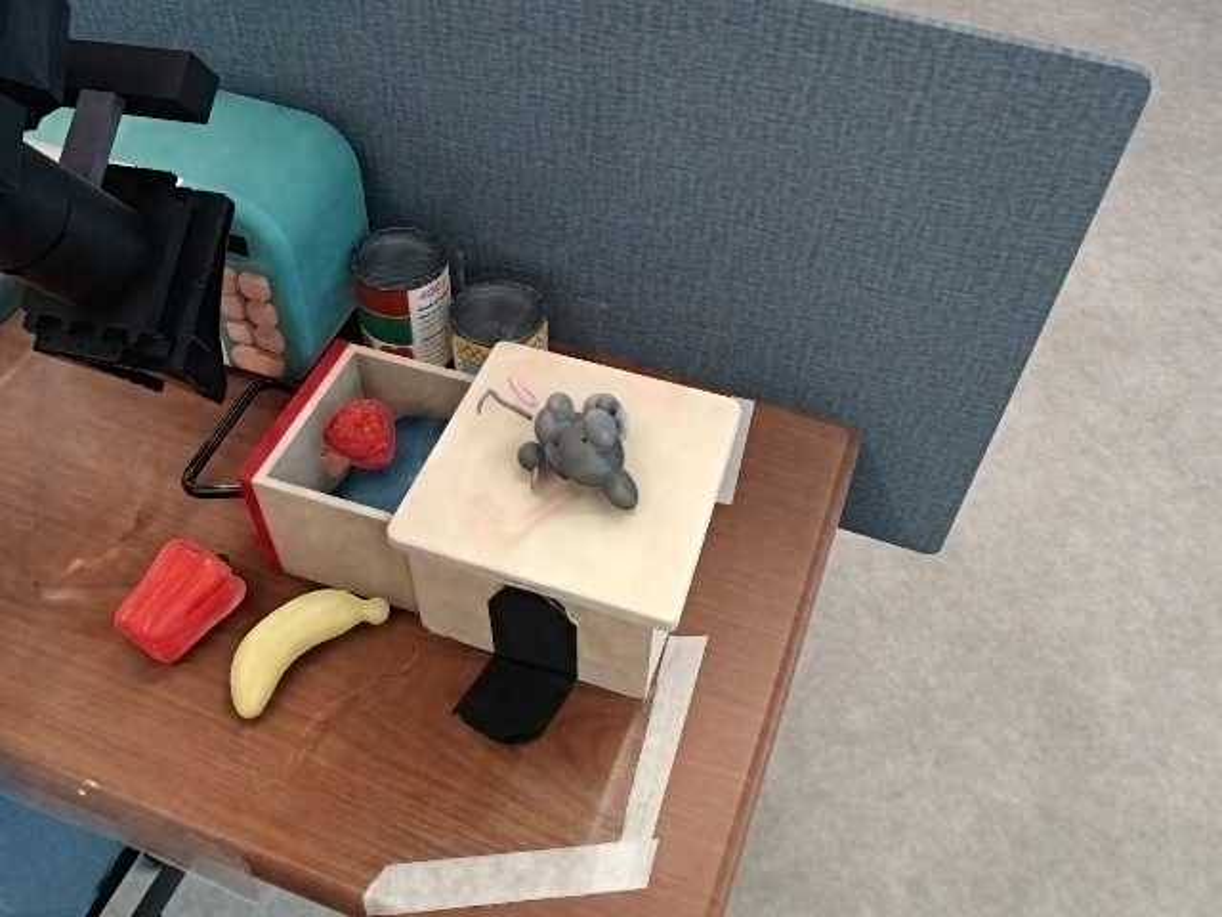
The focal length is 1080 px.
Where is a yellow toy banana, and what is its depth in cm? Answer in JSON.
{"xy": [302, 614], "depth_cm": 59.4}
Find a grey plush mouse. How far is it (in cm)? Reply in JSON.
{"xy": [583, 438], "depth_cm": 53.6}
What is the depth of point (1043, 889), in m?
1.203
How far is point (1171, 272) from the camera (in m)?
1.908
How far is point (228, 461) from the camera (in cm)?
69.6
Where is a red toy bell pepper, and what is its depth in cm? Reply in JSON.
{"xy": [174, 619], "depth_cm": 58.1}
